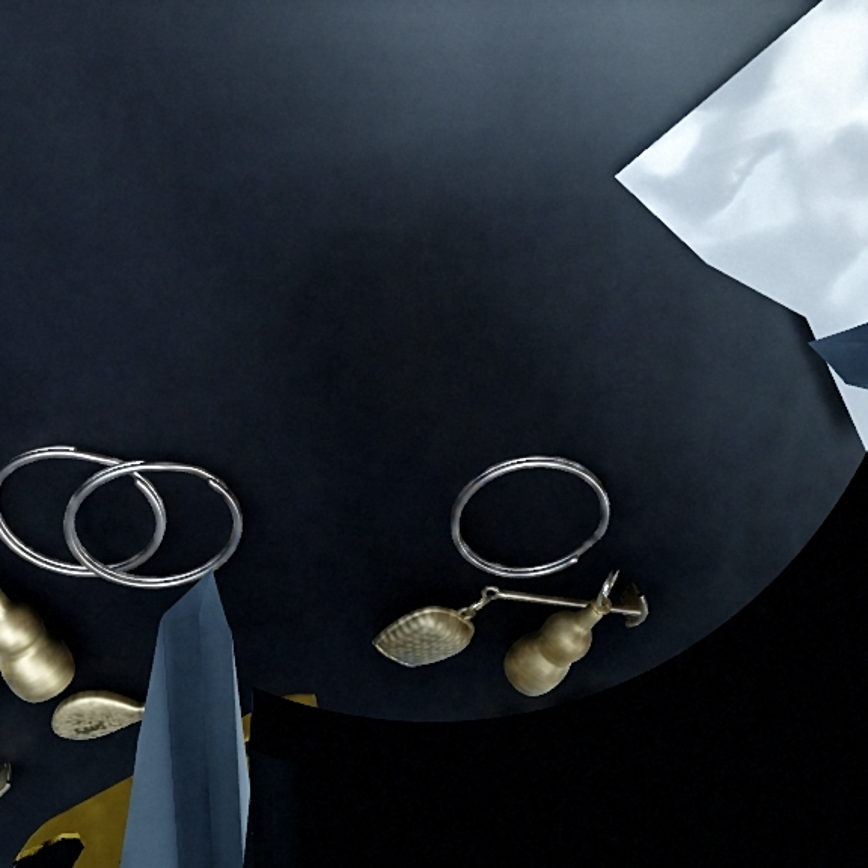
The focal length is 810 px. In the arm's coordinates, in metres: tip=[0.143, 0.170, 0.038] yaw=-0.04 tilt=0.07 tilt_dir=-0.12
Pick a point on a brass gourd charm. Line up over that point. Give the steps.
Brass gourd charm: at (534, 654)
Where the gripper would land: (452, 528)
Gap right in the picture ≈ 0.016 m
Gap up in the picture ≈ -0.028 m
Picture right, in the arm's axes = (cos(yaw), sin(yaw)) = (cos(-0.04), sin(-0.04)) = (0.999, -0.040)
Picture up, in the arm's axes = (-sin(yaw), cos(yaw)) = (0.040, 0.999)
Move = gap right × picture right + gap up × picture up = 0.016 × (0.999, -0.040) + (-0.028) × (0.040, 0.999) = (0.015, -0.029) m
Target = tip + move = (0.143, 0.170) + (0.015, -0.029) = (0.158, 0.141) m
Length of the move = √(0.015² + (-0.029)²) = 0.033 m
Lined up already (within 0.02 m)? 0.033 ≥ 0.02, so no
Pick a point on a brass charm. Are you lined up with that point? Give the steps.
Brass charm: at (103, 718)
Where the gripper would land: (452, 528)
Gap right in the picture ≈ -0.070 m
Gap up in the picture ≈ -0.046 m
Picture right, in the arm's axes = (cos(yaw), sin(yaw)) = (cos(-0.04), sin(-0.04)) = (0.999, -0.040)
Picture up, in the arm's axes = (-sin(yaw), cos(yaw)) = (0.040, 0.999)
Move = gap right × picture right + gap up × picture up = -0.070 × (0.999, -0.040) + (-0.046) × (0.040, 0.999) = (-0.072, -0.043) m
Target = tip + move = (0.143, 0.170) + (-0.072, -0.043) = (0.071, 0.127) m
Length of the move = √((-0.072)² + (-0.043)²) = 0.084 m
Lined up (within 0.02 m)? 0.084 ≥ 0.02, so no
